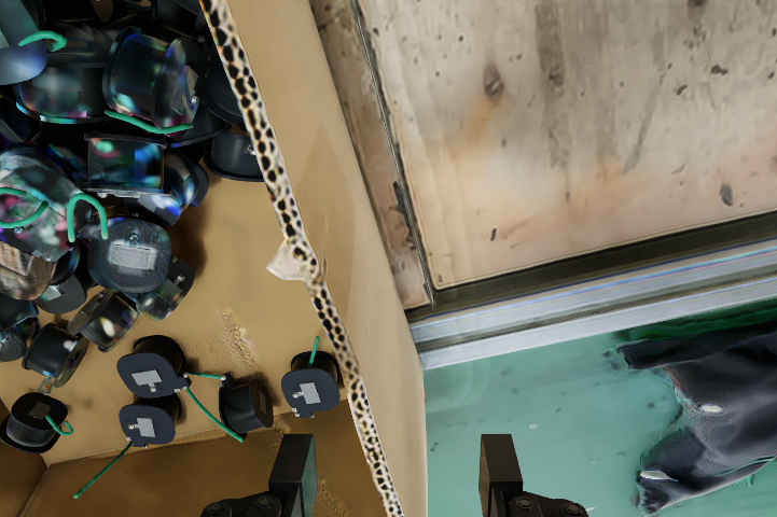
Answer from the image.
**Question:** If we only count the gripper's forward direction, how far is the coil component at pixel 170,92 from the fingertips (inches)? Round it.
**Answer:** 4

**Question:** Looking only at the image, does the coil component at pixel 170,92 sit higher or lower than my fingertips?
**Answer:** Higher.

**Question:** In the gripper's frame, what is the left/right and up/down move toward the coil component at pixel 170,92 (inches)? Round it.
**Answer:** left 3; up 3

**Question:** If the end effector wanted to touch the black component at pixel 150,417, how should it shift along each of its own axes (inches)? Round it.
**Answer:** left 7; down 5; forward 8

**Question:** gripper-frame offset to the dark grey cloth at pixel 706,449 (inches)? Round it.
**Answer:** right 9; down 7; forward 10

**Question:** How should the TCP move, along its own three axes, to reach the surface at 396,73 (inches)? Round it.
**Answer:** left 0; up 3; forward 9

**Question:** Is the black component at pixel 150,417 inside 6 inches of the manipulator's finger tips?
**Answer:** Nope.

